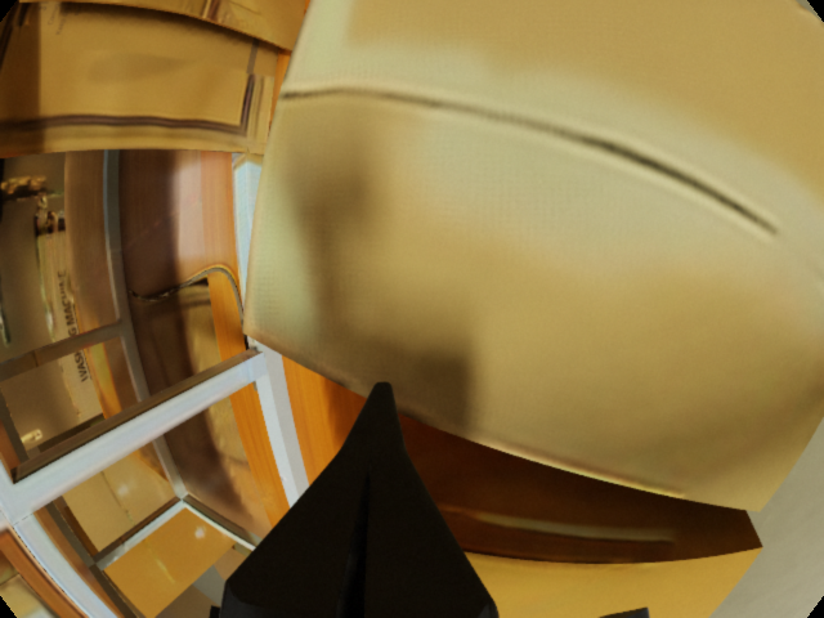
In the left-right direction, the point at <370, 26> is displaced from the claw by 9 mm left.
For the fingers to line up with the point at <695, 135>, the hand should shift 110 mm right.
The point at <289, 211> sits 92 mm from the gripper's fingertips.
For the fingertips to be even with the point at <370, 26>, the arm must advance 92 mm.
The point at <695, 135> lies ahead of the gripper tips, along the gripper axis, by 34 mm.
